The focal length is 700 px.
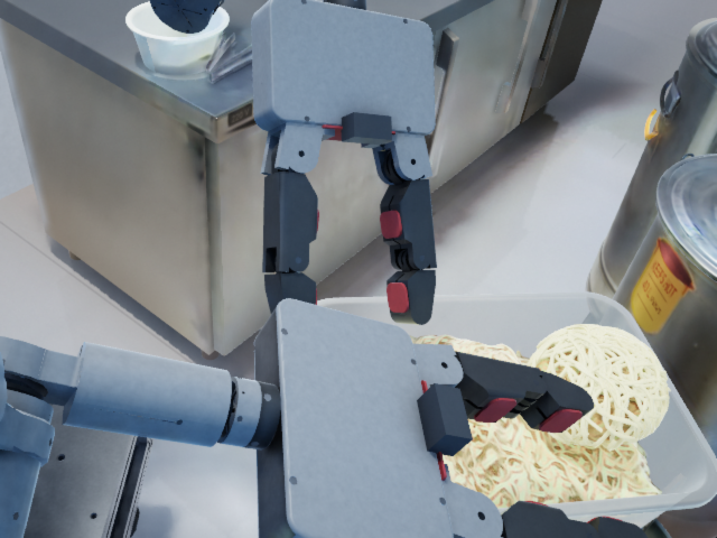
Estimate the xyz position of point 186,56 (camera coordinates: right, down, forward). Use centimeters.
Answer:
(-31.2, -38.6, 127.5)

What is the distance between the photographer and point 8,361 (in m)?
0.36

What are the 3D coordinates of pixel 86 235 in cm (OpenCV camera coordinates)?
(-69.6, -8.5, 179.9)

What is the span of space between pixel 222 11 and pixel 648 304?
927mm

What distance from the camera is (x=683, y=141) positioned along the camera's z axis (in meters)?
1.19

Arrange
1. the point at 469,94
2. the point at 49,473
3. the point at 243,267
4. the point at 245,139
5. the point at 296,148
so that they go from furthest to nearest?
the point at 469,94 > the point at 243,267 > the point at 245,139 > the point at 49,473 > the point at 296,148

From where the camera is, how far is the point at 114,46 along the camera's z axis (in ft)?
4.47

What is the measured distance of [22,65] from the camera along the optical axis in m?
1.56

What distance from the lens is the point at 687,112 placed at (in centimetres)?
117.5

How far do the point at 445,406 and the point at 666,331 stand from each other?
57.9 cm

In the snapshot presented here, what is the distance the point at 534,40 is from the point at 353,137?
194.0 centimetres

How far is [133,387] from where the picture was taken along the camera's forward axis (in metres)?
0.40

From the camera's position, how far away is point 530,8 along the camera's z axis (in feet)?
6.89

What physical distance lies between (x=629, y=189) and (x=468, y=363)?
978 mm

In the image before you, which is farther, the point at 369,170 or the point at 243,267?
the point at 369,170

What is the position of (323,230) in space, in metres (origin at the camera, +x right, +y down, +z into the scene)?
(-0.090, -0.099, 1.790)

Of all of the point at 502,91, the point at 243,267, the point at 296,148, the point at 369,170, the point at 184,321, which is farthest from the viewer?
the point at 502,91

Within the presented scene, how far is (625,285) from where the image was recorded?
1043mm

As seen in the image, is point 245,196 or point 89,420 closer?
point 89,420

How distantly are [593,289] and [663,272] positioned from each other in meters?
0.59

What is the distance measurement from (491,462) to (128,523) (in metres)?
0.79

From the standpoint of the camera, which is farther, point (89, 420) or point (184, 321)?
point (184, 321)

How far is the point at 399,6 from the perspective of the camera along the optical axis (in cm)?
166.3
